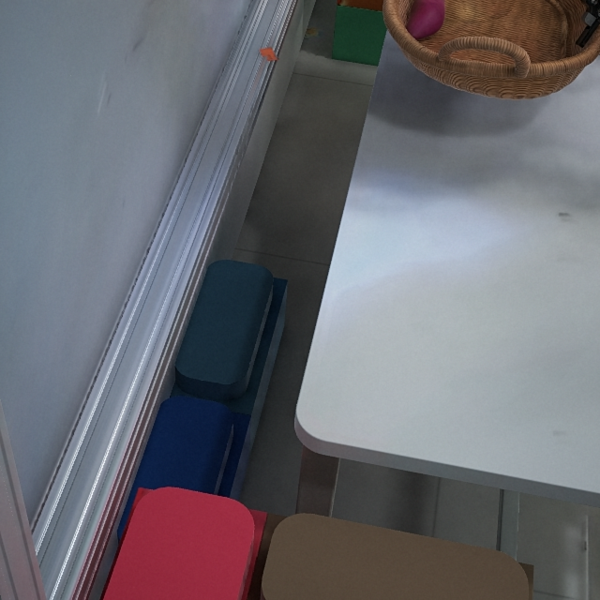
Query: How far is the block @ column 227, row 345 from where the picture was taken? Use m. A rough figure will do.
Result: 1.65 metres
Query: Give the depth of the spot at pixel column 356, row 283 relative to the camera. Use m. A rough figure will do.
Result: 1.21 metres
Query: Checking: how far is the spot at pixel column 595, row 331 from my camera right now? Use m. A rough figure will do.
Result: 1.18 metres
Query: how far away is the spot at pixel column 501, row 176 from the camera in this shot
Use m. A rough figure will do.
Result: 1.36 metres
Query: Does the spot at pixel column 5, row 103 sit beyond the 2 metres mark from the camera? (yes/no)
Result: No
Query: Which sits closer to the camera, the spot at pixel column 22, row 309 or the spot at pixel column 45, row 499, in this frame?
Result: The spot at pixel column 22, row 309
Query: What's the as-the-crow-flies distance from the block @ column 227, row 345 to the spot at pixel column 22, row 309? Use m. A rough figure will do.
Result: 0.77 metres
